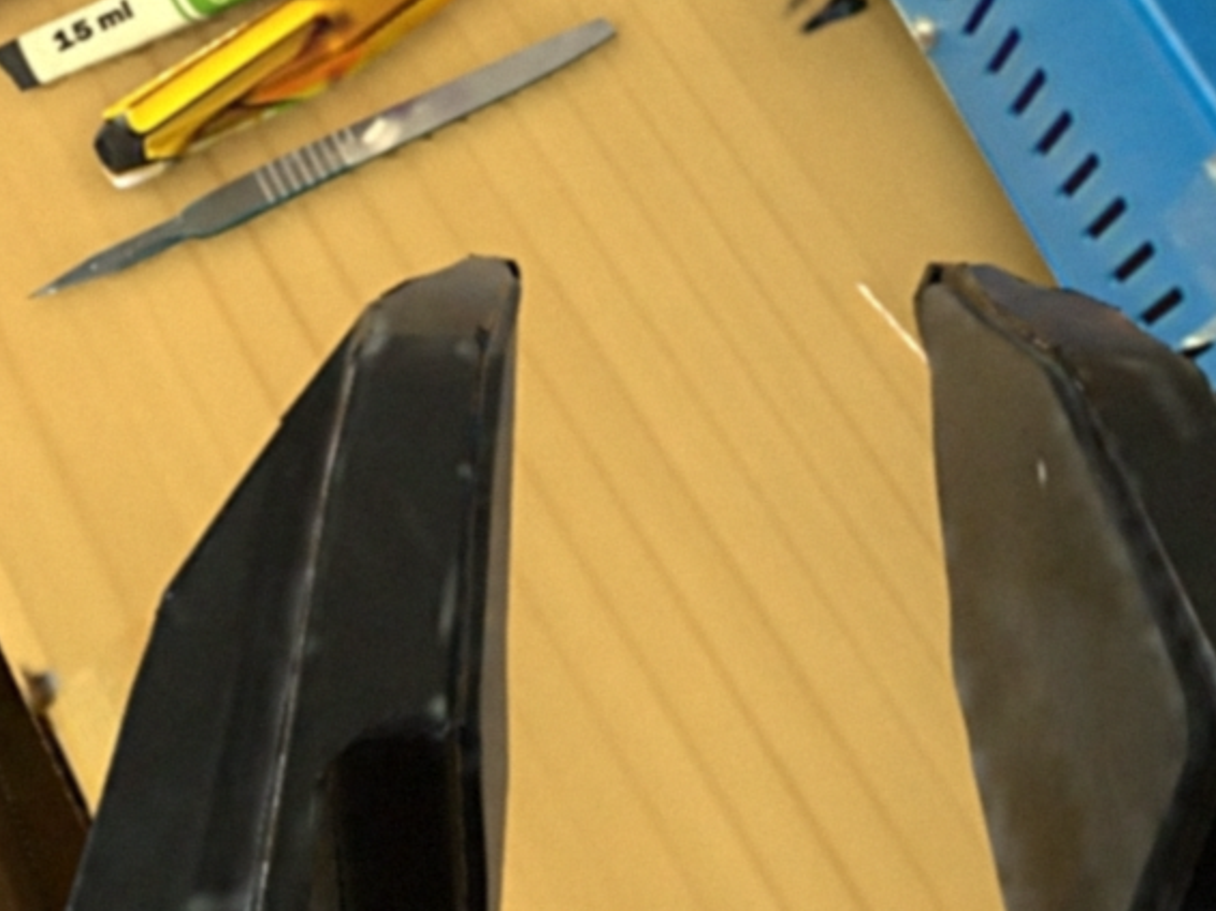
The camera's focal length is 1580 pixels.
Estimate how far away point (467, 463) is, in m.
0.072
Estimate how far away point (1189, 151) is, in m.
0.275
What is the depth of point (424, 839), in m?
0.063
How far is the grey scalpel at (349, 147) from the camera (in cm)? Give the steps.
Physical size ≈ 13.4 cm
Opposite edges: (45, 294), (608, 23)
Size in pixels = sqrt((608 - 45)^2 + (294 - 23)^2) = 625 px
Distance from the camera = focal length * physical size / size in pixels = 1580 * 13.4 / 625 = 33.9 cm
